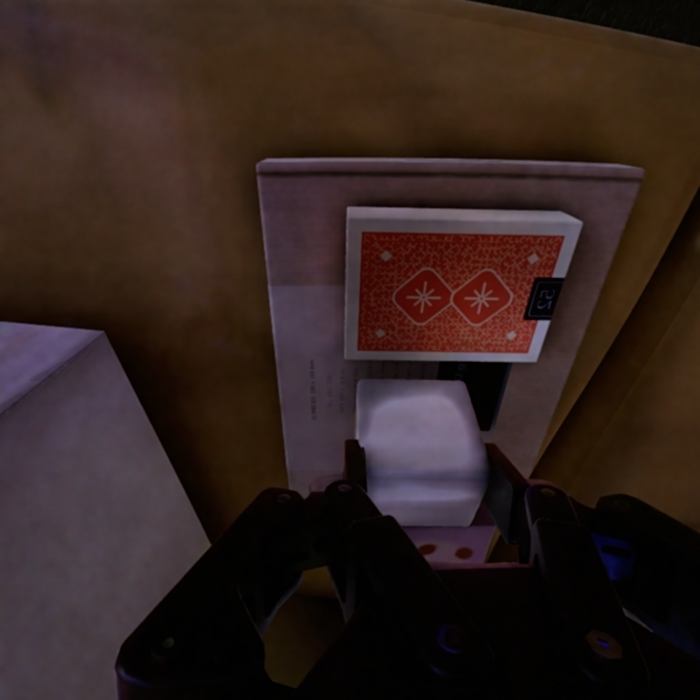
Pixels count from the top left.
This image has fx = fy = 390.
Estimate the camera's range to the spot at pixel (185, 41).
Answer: 0.172 meters.
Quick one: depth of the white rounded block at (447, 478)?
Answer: 0.145 meters.
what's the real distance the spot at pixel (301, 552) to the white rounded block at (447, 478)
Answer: 0.062 meters.
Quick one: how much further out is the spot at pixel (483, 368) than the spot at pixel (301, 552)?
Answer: 0.100 meters.
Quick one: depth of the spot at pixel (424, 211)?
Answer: 0.159 meters.
